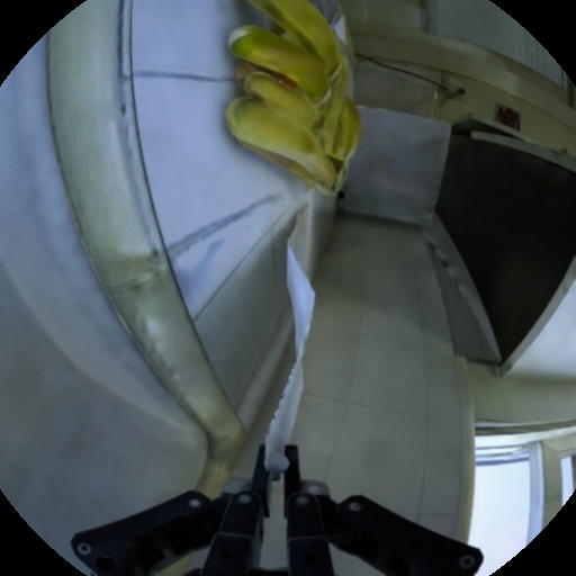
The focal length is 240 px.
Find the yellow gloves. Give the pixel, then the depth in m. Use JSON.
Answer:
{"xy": [281, 129], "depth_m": 0.111}

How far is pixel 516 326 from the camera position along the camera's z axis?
0.818ft

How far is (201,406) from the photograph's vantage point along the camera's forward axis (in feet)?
0.471

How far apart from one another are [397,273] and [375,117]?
0.363m

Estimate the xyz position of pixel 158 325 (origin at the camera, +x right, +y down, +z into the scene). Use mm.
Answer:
(-57, 17, 95)

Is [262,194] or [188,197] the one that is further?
[262,194]

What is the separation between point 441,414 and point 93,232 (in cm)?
35.0

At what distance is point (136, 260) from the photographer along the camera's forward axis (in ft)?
0.251

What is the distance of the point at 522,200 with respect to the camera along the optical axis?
24.6 centimetres

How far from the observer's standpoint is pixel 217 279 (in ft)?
0.418

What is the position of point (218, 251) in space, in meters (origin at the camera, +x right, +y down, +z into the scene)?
(-0.036, -0.019, 0.123)

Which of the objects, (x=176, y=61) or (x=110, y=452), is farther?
(x=110, y=452)

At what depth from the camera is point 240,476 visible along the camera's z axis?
0.189m

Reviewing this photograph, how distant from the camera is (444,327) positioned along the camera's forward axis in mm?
336

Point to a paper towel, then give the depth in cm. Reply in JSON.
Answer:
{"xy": [300, 303], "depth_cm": 14.2}

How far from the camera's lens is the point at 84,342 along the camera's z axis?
0.337ft

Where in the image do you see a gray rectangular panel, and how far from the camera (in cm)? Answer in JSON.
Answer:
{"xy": [417, 146], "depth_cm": 44.6}

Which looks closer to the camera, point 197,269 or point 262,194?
point 197,269

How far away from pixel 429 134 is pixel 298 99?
1.663 feet

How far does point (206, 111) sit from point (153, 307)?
0.291 ft
